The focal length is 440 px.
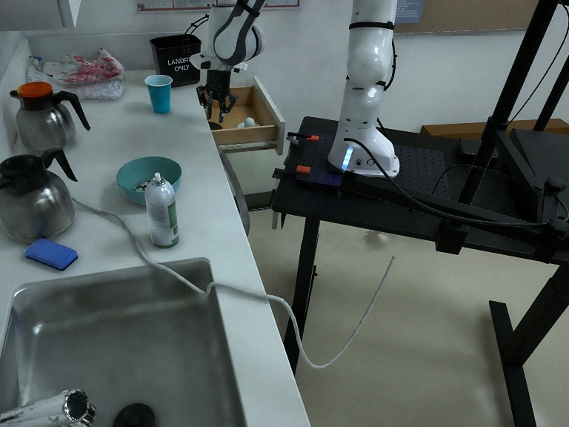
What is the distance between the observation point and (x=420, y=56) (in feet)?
7.400

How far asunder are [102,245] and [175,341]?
0.289 m

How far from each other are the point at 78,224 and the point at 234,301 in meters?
0.466

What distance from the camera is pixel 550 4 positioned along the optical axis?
0.818 m

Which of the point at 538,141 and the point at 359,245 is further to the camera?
the point at 359,245

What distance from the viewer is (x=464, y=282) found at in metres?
2.231

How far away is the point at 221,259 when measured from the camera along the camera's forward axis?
40.41 inches

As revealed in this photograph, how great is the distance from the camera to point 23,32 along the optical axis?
1.645m

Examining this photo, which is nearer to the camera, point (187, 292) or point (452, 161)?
point (187, 292)

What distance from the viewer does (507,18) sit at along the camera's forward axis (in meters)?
2.264

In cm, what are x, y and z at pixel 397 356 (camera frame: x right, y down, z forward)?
(47.5, 60.5, 186.5)

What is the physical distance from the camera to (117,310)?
1049mm

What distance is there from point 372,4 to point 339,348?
134.6 centimetres

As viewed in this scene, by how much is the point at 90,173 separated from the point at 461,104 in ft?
6.827

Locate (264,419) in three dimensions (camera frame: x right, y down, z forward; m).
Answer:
(-0.035, 0.351, 0.742)

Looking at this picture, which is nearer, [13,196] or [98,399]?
[98,399]

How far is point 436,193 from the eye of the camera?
1.313m
